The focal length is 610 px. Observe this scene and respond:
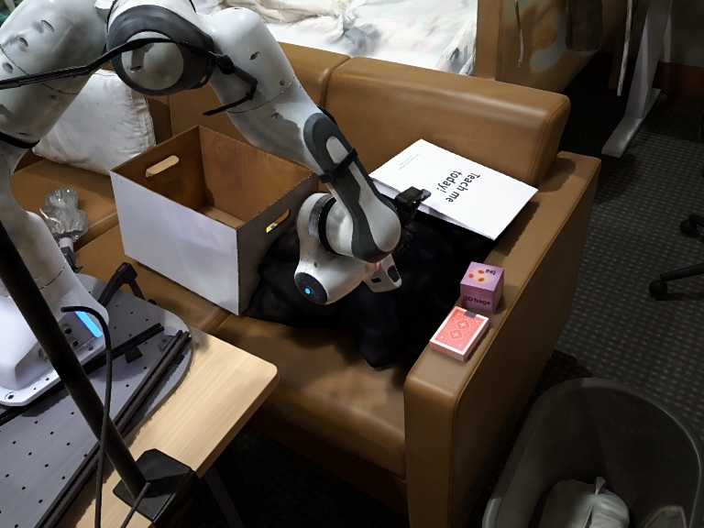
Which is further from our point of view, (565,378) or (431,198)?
(565,378)

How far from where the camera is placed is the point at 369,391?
1.29 m

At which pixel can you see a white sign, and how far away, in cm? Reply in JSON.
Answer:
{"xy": [452, 190], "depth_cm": 128.5}

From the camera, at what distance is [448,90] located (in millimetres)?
1423

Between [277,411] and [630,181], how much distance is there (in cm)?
182.8

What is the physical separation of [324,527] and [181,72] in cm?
125.3

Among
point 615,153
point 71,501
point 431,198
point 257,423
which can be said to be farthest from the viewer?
point 615,153

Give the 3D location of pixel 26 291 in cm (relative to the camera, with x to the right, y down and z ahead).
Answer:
(-31.6, 2.6, 58.8)

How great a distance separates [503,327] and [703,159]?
6.461 ft

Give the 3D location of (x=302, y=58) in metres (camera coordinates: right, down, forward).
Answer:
(-0.132, -0.556, 1.637)

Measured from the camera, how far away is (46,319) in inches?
24.29

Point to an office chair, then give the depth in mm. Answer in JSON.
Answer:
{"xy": [697, 269], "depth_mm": 1945}

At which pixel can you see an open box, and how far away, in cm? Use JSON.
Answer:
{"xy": [245, 195], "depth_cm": 172.4}

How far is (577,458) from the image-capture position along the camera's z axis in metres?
1.54

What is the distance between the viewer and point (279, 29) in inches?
89.22

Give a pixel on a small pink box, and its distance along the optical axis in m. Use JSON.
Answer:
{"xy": [481, 290], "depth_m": 1.078}

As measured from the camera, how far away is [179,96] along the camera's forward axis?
1.86 meters

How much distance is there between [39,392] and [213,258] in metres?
0.55

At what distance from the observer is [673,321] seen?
1.95 m

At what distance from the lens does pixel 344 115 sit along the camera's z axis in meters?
1.57

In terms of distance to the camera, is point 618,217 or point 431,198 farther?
point 618,217
